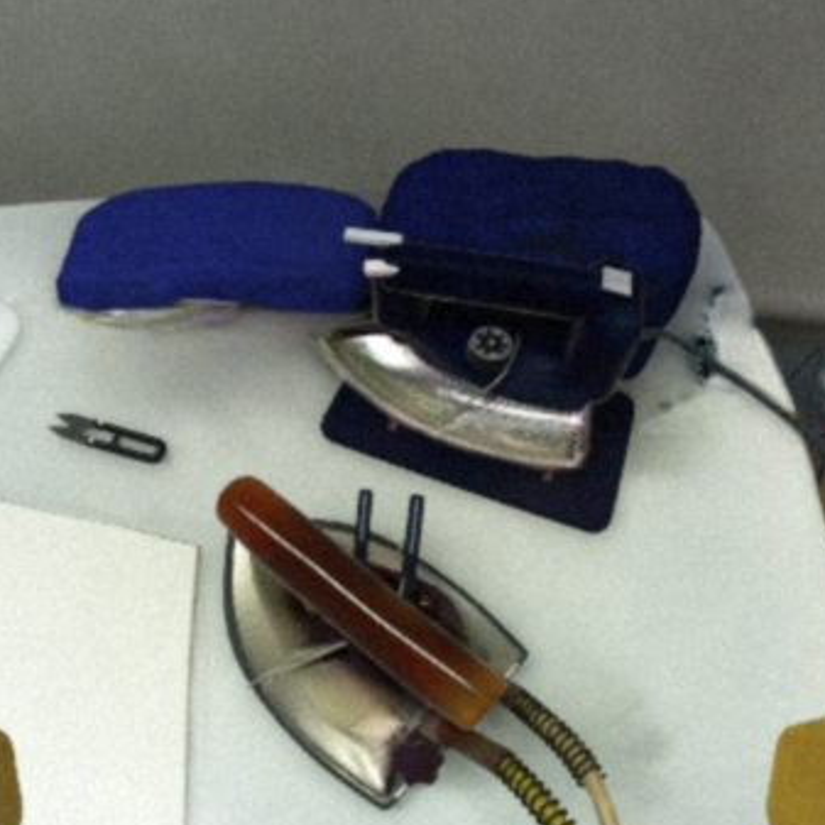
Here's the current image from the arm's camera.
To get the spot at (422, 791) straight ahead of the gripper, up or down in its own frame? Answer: down
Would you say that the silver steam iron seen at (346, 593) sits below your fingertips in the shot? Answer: no
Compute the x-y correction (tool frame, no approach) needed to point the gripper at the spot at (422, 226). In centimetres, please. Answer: right 2.4 centimetres, up 20.9 centimetres
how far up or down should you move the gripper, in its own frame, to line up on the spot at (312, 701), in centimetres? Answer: down 8.1 centimetres
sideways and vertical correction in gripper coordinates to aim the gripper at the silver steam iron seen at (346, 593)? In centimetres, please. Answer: left 1.9 centimetres, down 1.8 centimetres
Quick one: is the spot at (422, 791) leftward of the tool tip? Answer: no
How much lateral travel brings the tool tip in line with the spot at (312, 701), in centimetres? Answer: left 3.8 centimetres
